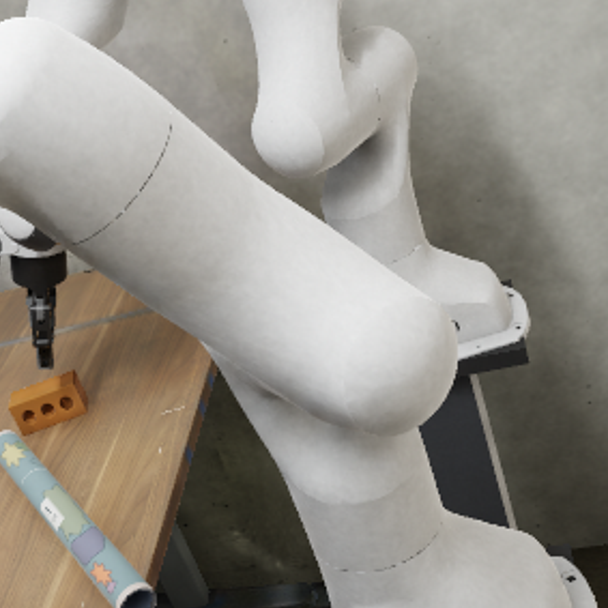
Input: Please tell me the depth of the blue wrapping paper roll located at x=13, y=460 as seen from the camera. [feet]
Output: Roughly 4.2 ft.
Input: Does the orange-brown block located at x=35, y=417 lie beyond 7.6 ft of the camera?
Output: No.
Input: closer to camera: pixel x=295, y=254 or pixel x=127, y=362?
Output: Pixel x=295, y=254.
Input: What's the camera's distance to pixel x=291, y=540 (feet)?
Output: Roughly 7.2 ft.
